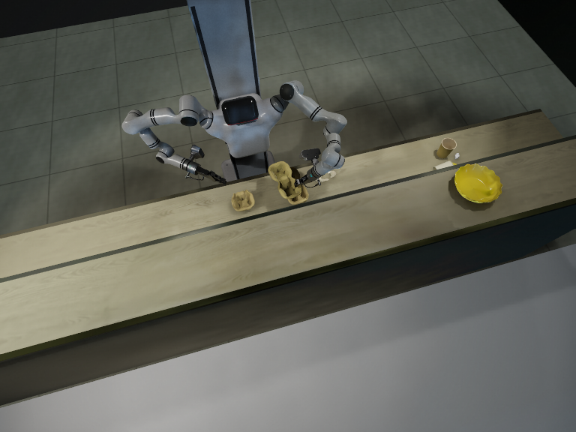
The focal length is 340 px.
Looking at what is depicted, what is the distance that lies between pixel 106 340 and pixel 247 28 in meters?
1.367

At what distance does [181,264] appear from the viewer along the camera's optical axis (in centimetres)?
131.2

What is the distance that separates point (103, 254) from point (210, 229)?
42.7 centimetres

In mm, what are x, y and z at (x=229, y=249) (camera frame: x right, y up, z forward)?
(-234, -133, 1337)

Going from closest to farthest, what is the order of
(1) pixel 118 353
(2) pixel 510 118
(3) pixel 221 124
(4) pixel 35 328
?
(4) pixel 35 328, (3) pixel 221 124, (1) pixel 118 353, (2) pixel 510 118

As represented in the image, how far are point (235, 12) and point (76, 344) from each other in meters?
1.395

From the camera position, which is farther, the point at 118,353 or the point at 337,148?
the point at 118,353

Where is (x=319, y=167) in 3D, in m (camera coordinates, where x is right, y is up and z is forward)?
(0.135, 0.204, 1.417)

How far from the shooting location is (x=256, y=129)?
1557 mm

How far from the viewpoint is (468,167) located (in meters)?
1.449

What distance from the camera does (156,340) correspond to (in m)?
1.607

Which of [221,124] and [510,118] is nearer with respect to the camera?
[221,124]

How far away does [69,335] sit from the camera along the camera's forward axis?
3.935 ft

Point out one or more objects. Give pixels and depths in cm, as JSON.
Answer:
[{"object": "tan cup carrier", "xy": [288, 193], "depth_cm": 166.4}, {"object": "yellow bowl", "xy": [482, 189], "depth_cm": 143.6}]

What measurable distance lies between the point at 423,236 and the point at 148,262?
1094 millimetres

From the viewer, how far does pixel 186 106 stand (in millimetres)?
1420

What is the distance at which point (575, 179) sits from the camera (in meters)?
1.457

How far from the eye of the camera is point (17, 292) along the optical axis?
1.273 meters
